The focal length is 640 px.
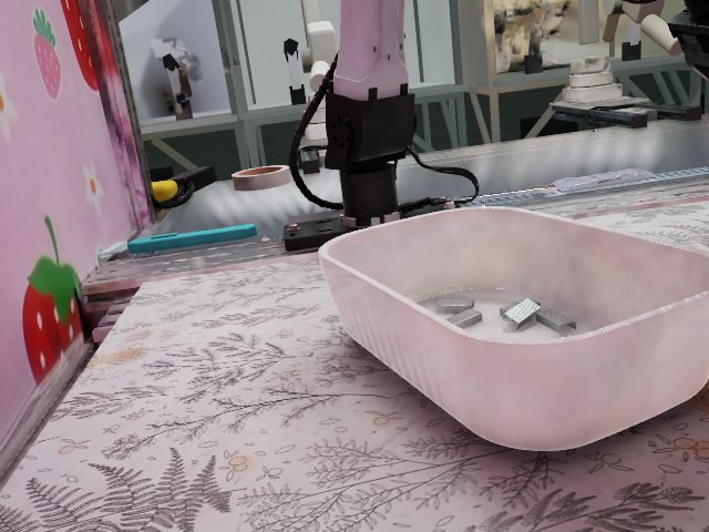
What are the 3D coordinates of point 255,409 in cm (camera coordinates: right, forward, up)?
(-5.9, 37.9, -8.5)

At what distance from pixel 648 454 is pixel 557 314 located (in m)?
0.150

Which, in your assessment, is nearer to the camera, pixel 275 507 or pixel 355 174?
pixel 275 507

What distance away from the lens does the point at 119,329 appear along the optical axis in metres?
0.536

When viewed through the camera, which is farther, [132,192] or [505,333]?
[132,192]

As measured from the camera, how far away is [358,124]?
623 millimetres

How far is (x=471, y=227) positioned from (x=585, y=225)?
0.353 feet

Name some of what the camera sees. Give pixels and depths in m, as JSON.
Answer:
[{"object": "translucent plastic pack", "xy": [565, 183], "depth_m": 0.791}, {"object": "grey staples", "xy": [454, 304], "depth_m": 0.474}]

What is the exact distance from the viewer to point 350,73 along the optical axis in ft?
2.031

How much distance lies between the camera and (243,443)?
0.345 meters

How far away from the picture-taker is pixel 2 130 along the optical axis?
542mm

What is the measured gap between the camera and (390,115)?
0.636 m

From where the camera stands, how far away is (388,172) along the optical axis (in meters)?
0.678

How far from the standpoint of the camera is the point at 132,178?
0.880 metres

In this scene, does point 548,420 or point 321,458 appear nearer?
point 548,420

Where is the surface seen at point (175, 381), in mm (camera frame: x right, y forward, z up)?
(-120, 428, -77)

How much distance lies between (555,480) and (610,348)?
65mm

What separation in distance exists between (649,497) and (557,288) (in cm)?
20.5
